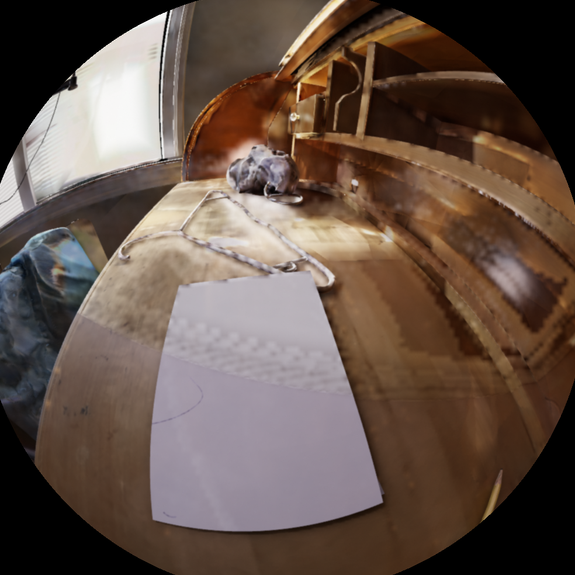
### Of the white paper located at (248, 402) and the drawstring bag located at (245, 175), which lies nearer to the camera?
white paper

### What is the distance between the camera and the thin bent white cord located at (331, 286)? Answer in millimeters. Digits only.
210

### From the viewpoint of this shot, is the roll top desk cover located at (288, 69) under 100 millimetres away? Yes or no?
no

### The surface at (332, 501) — depth? Answer in millimeters. Digits only.
71

### Given the surface at (353, 480) and the surface at (198, 425), return the one farther from the camera.
surface at (198, 425)

